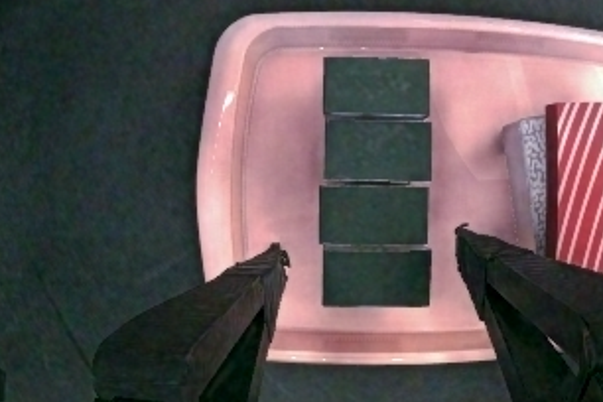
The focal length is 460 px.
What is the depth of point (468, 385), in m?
0.195
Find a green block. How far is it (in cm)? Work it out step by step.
Position in the image: (361, 158)
Edges: (325, 151), (431, 151)
Span in pixels = 431 − 325 = 106 px
Real span ≈ 3.7 cm
Depth = focal length × real span / span in pixels = 460 × 3.7 / 106 = 16.1 cm
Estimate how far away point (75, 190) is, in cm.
19.8
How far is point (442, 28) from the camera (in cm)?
18.7
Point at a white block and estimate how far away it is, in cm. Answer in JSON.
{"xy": [523, 146], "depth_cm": 17.3}
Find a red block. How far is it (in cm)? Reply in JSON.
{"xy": [568, 198], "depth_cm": 16.0}
